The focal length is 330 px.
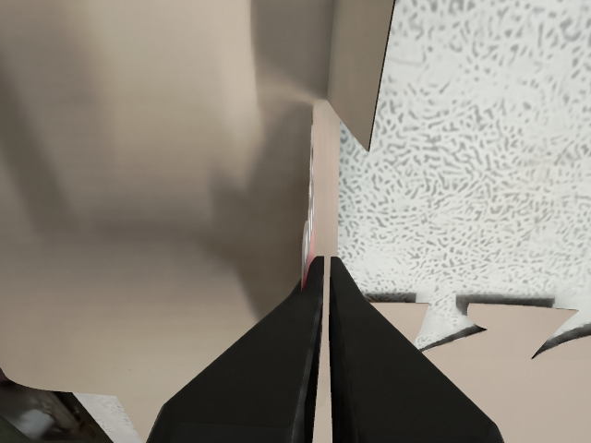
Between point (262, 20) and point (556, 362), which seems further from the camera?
point (556, 362)

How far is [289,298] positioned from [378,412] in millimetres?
38

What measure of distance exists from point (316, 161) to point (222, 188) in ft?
0.129

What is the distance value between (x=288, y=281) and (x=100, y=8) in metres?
0.119

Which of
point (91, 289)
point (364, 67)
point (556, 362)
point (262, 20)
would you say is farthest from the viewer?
point (556, 362)

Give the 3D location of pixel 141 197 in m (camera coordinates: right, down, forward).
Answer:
(-0.063, -0.010, 0.138)

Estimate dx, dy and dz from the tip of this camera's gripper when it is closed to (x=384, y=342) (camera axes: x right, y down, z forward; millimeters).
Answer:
(5, 6, -57)

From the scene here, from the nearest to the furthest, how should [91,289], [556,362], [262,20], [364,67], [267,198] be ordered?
[364,67] < [262,20] < [267,198] < [91,289] < [556,362]

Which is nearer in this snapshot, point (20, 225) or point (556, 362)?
point (20, 225)

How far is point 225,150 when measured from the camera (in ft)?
0.424

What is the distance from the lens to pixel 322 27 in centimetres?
10.9

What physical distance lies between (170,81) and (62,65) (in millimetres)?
37

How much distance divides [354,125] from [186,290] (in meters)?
0.107

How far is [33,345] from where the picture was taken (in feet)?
0.574

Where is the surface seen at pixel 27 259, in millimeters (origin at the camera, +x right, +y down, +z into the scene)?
(-120, 17, 154)

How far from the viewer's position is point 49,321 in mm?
167

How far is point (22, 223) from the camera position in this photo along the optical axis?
0.481 ft

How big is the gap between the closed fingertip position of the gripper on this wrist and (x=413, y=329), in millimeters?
104

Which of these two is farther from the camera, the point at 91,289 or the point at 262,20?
the point at 91,289

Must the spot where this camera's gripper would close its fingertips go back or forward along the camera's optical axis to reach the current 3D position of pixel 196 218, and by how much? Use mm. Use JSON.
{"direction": "forward", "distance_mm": 21}

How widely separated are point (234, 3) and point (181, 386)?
174 millimetres

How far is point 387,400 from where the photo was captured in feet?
0.156

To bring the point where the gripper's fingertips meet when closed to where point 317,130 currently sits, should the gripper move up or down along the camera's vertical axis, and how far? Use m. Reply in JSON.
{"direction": "up", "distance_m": 0.052}

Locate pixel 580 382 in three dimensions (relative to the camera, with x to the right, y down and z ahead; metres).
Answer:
(0.199, 0.112, 0.221)

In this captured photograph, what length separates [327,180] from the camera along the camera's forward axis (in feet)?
0.428

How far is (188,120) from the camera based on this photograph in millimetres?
126

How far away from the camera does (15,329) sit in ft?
0.562
